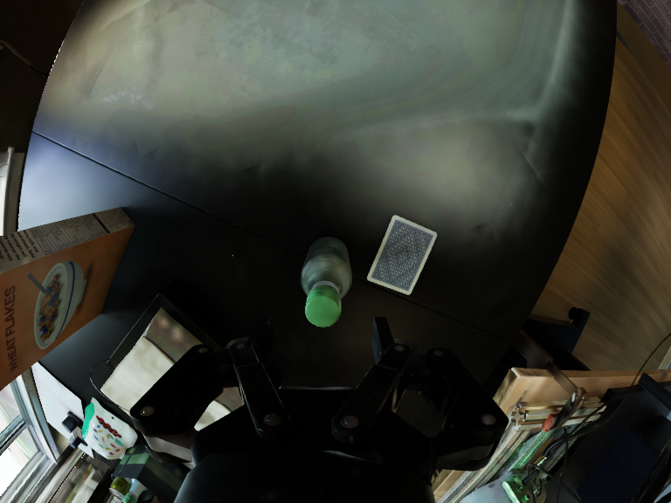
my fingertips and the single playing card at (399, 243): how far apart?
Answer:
About 19.9 cm straight-line.
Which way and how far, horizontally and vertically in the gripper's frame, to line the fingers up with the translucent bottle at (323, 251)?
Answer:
In the gripper frame, pointing the fingers straight at the translucent bottle at (323, 251) calls for a shift of 0.3 cm left and 2.8 cm up.
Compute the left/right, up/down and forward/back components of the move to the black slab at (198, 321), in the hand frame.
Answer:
Roughly 17.4 cm left, 8.2 cm down and 15.0 cm forward.
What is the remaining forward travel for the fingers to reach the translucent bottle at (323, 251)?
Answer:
Roughly 9.2 cm.
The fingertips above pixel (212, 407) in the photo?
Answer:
Yep.
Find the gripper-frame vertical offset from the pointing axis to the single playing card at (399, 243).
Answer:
In the gripper's frame, the vertical correction needed to align with the single playing card at (399, 243) is 1.8 cm up.
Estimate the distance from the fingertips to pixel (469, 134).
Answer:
Roughly 30.0 cm.
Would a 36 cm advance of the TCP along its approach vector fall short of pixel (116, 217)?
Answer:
Nope.
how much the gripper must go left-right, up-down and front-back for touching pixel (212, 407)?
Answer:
15.1 cm left, 18.0 cm down and 9.3 cm forward, relative to the hand.
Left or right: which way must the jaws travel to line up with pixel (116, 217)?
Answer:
My answer: left.
